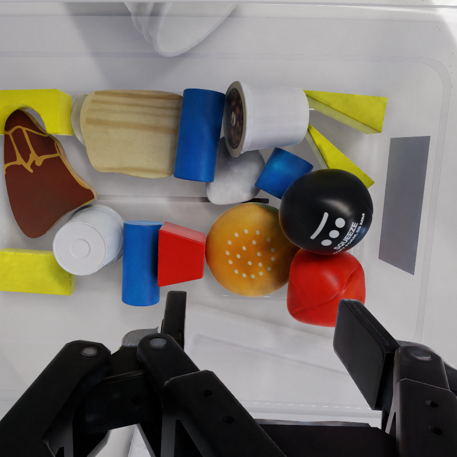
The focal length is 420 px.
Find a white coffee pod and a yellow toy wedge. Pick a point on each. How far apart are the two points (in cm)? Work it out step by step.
White coffee pod: pixel (254, 126), depth ≈ 26.6 cm
Yellow toy wedge: pixel (352, 112), depth ≈ 28.2 cm
Difference across the image ≈ 6.9 cm
Depth difference = 28.2 - 26.6 = 1.6 cm
Total distance = √(difference across the image² + depth difference²) = √(6.9² + 1.6²) = 7.1 cm
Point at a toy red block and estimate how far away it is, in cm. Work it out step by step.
Location: (187, 247)
Opposite edges: (158, 253), (204, 254)
Span in pixels = √((204 - 158)² + (254 - 253)²) = 46 px
True span ≈ 3.2 cm
Distance = focal length × true span / span in pixels = 420 × 3.2 / 46 = 29.2 cm
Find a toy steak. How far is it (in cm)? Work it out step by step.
Location: (34, 164)
Opposite edges: (4, 136), (63, 217)
Span in pixels = √((63 - 4)² + (217 - 136)²) = 100 px
True span ≈ 7.2 cm
Distance = focal length × true span / span in pixels = 420 × 7.2 / 100 = 30.2 cm
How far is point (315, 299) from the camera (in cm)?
27.3
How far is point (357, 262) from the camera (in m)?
0.29
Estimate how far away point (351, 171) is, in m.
0.29
